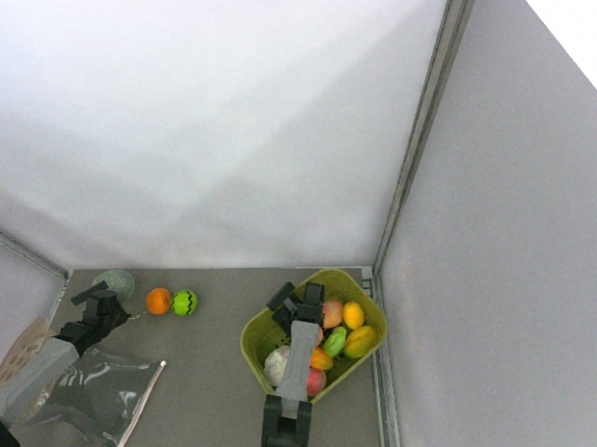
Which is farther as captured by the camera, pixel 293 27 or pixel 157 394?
pixel 157 394

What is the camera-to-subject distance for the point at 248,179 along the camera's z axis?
81.2cm

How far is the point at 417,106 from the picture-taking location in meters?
0.624

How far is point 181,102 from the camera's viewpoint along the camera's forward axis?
627mm

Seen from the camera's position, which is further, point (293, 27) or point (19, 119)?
point (19, 119)

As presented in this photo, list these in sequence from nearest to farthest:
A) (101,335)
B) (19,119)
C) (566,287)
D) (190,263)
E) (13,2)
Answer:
(566,287) → (13,2) → (19,119) → (101,335) → (190,263)

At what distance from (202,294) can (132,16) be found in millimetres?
893

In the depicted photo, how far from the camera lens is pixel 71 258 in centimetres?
120.0

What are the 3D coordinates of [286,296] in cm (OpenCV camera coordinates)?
(-3.2, 20.4, 91.9)

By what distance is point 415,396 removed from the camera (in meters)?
0.789

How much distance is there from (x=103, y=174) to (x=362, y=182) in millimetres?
637

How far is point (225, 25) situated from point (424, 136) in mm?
411

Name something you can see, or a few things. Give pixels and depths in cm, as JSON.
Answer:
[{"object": "small green fake food", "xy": [338, 336], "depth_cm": 98.7}, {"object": "yellow mango", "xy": [351, 318], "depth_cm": 100.4}, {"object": "orange fake food", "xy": [157, 305], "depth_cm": 110.3}]

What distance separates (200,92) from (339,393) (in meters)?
0.891

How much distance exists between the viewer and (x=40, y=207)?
930 millimetres

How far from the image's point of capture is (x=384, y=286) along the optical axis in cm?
114.2

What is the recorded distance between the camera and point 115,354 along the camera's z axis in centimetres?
108.5

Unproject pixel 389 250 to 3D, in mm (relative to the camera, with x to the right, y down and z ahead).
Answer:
(289, 87, 1044)
